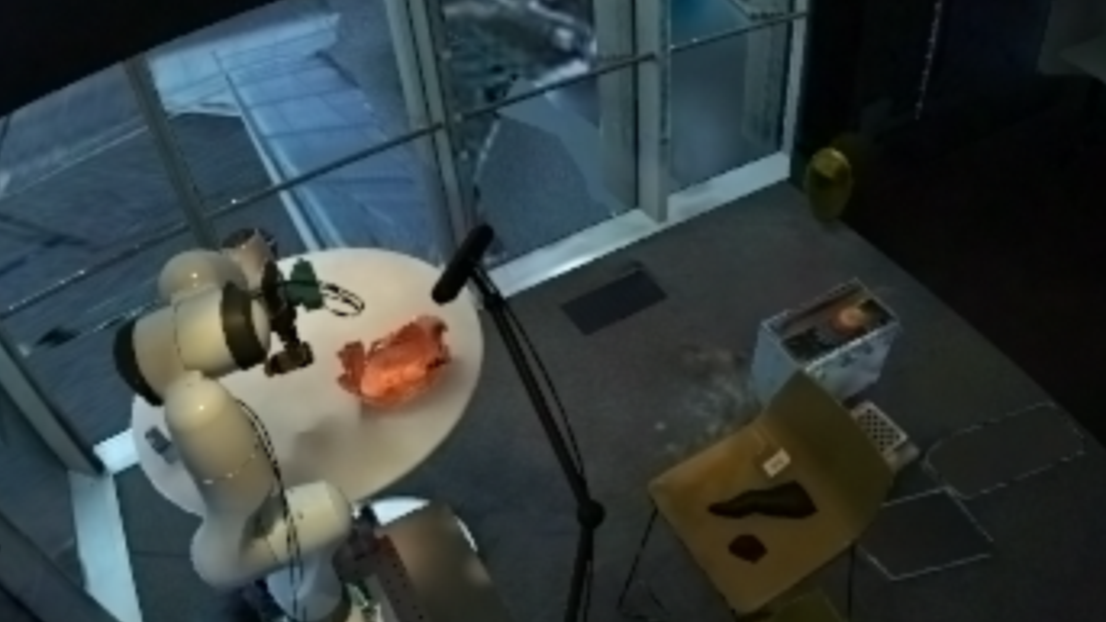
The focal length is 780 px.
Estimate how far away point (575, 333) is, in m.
3.308
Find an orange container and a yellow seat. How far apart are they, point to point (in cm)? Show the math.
Orange container: pixel (417, 365), depth ≈ 181.0 cm
Yellow seat: pixel (827, 472), depth ≈ 183.0 cm
Offset across the image ≈ 104.9 cm
Depth offset = 183.0 - 181.0 = 2.0 cm
Distance = √(offset across the image² + depth offset²) = √(104.9² + 2.0²) = 104.9 cm
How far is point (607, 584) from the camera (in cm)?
251.0
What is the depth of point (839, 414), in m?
1.748
